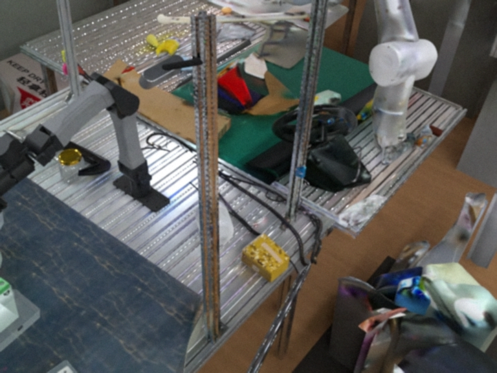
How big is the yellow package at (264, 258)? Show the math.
True size ≈ 12.3 cm
Opposite edges: (249, 243), (280, 274)
Apparent size = sqrt((280 - 249)^2 + (274 - 243)^2) = 44 px
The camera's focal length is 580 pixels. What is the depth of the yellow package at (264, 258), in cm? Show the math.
Distance from the camera = focal length * true size / apparent size = 580 * 12.3 / 44 = 162.1 cm
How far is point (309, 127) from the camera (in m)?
1.561
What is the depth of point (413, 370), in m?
1.782
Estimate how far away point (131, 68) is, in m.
2.414
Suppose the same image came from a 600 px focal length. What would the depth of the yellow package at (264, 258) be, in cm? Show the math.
Distance from the camera = focal length * true size / apparent size = 600 * 12.3 / 44 = 167.7 cm
